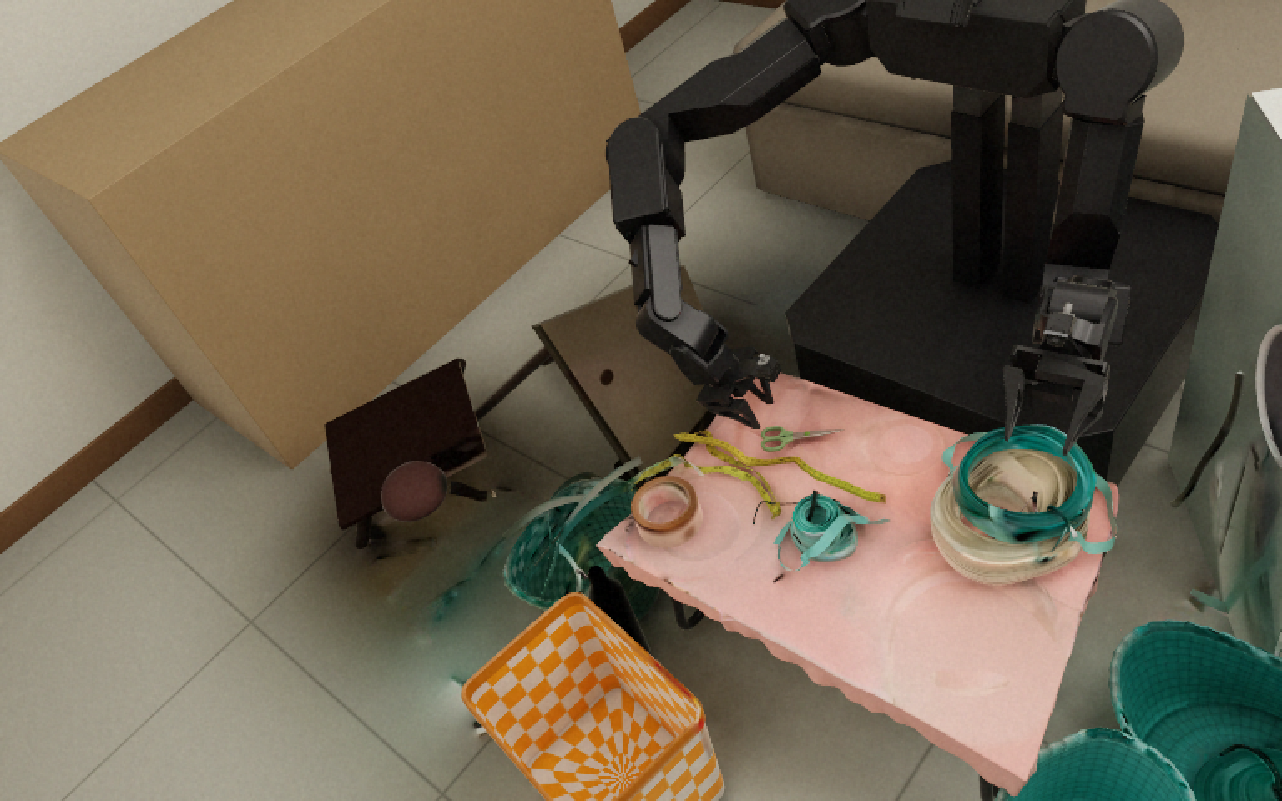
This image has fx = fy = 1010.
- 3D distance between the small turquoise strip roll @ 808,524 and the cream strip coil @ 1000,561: 0.8 feet.
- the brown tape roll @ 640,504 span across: 0.3 feet.
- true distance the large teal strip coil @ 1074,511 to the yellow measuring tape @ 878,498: 0.9 feet.
